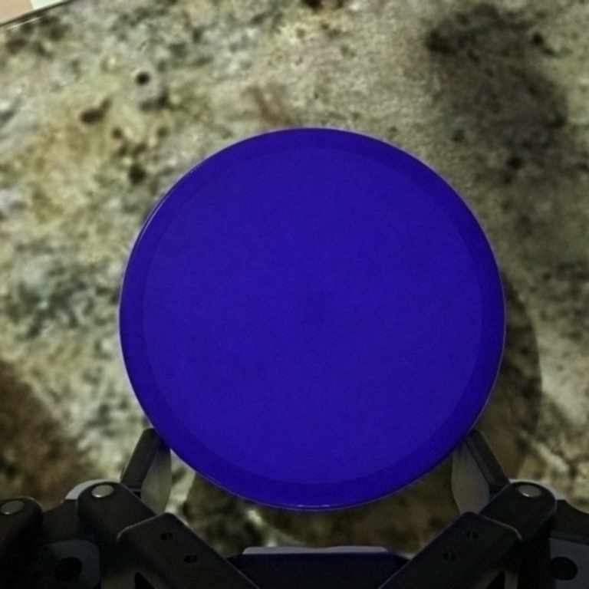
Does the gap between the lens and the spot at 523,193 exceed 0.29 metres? No
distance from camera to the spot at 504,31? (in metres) I'd estimate 0.239 metres.
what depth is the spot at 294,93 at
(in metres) The spot at 294,93 sits about 0.236 metres away.
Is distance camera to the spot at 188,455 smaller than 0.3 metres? Yes
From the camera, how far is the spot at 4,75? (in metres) 0.238 metres.
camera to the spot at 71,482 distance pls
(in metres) It's about 0.215 metres away.
